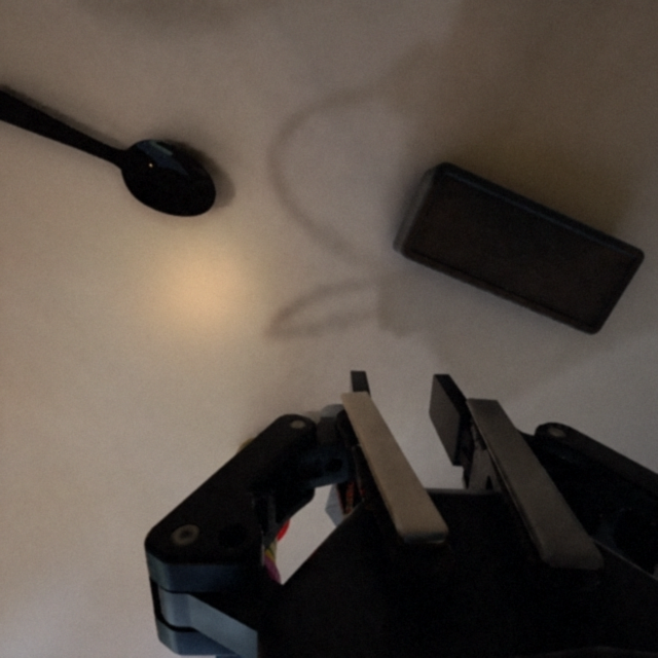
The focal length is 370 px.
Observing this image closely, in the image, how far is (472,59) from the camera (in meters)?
0.201

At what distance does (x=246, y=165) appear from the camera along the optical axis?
0.708 ft

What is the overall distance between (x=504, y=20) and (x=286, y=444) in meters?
0.238

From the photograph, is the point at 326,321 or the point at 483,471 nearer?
the point at 483,471

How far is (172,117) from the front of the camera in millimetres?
209

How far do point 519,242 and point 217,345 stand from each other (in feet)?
0.624

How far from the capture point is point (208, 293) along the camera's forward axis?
0.237 meters

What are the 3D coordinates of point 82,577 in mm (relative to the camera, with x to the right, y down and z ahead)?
(-198, 200, 302)

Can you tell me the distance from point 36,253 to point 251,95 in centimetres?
16.1

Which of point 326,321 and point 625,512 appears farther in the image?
point 326,321

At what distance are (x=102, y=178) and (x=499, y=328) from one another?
25.9 centimetres

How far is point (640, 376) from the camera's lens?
25.4cm

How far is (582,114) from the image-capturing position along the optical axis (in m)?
0.209

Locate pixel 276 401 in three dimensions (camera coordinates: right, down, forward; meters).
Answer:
(-0.036, 0.050, 0.258)

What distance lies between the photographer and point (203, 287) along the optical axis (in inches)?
9.27

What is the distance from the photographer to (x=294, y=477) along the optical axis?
0.118m

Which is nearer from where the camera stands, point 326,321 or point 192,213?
point 192,213
